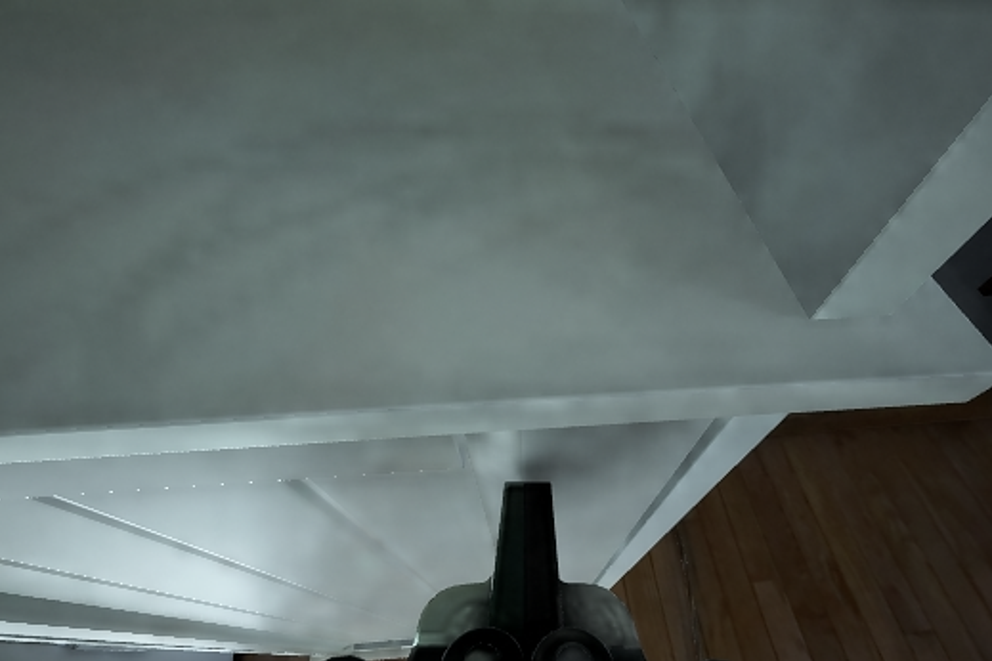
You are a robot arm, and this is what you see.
From the hand camera's perspective, pixel [79, 157] is offset from the gripper centerline by 0.081 m up.
Projected onto the approach axis, the distance from the fingertips to pixel [35, 505] comes to 0.014 m.
In the end effector's own frame, reaching pixel [98, 50] takes a move of 0.118 m to the left, 0.111 m up and 0.053 m forward.
Pixel [79, 157] lies to the gripper's left.
Centering the tool tip on pixel [35, 505] calls for a sideways translation of 0.139 m to the left.
The forward distance from the fingertips along the gripper's pointing direction to pixel [79, 157] is 0.008 m.
